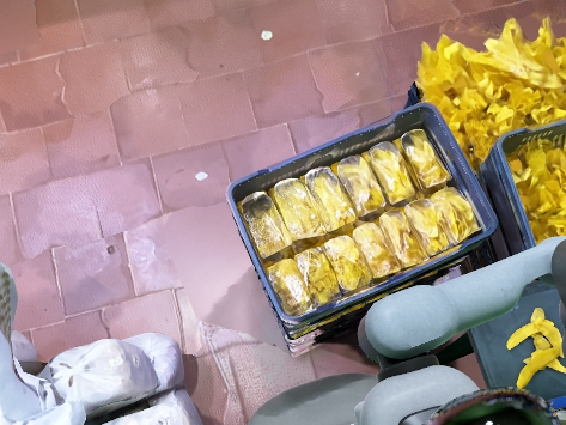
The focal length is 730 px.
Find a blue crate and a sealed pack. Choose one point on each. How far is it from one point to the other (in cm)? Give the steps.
Blue crate: at (438, 135), depth ≈ 194.7 cm
Sealed pack: at (379, 161), depth ≈ 195.7 cm
Difference across the image ≈ 16.7 cm
Depth difference = 195.7 − 194.7 = 1.0 cm
Straight-line distance = √(difference across the image² + depth difference²) = √(16.7² + 1.0²) = 16.7 cm
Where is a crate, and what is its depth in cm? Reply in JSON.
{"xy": [336, 329], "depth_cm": 230.0}
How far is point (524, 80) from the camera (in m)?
2.217
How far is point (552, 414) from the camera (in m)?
0.866
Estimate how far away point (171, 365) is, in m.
2.286
